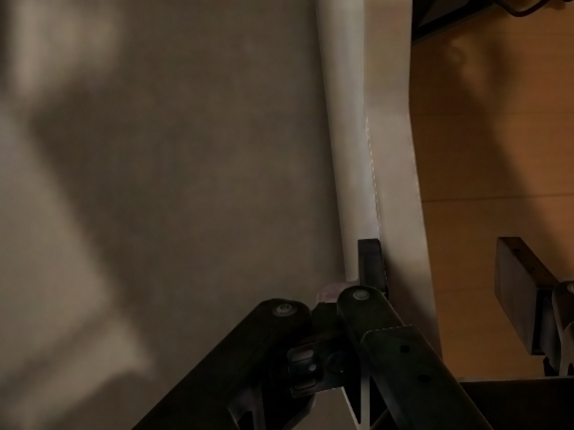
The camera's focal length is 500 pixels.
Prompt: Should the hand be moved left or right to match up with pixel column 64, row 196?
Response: Left

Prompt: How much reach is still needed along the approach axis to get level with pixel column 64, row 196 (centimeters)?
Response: 5.1 cm

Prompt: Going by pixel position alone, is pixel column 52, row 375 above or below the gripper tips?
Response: Below

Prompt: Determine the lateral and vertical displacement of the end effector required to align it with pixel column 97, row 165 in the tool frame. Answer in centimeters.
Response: 13.9 cm to the left, 2.1 cm up

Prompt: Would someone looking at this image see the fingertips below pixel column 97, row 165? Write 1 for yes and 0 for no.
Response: 1

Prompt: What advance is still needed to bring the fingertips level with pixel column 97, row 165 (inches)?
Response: 2.3 in

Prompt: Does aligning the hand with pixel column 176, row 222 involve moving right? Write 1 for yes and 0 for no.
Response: 0

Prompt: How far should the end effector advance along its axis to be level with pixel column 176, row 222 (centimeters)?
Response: 5.3 cm

